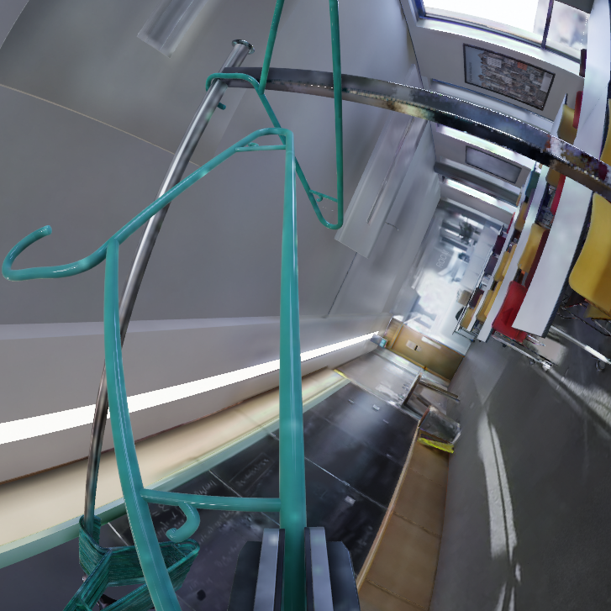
1. How far into the scene is the spot at pixel (x=129, y=308), counting from the camera?
449 millimetres
2. How far off is the green hanger at (x=336, y=55) from whoever took this picture?
269 millimetres
3. depth of the metal clothes rack at (x=542, y=144)
226 millimetres
4. How much is the distance from the green hanger at (x=336, y=55) to the metal clothes rack at (x=542, y=144)?
221 millimetres
5. Can you measure the spot at pixel (x=310, y=593) to the spot at pixel (x=251, y=590)?
16 millimetres
6. Distance of the spot at pixel (x=310, y=593) from the lens?
60 millimetres
7. closer to camera: the spot at pixel (x=251, y=590) or the spot at pixel (x=339, y=209)?
the spot at pixel (x=251, y=590)
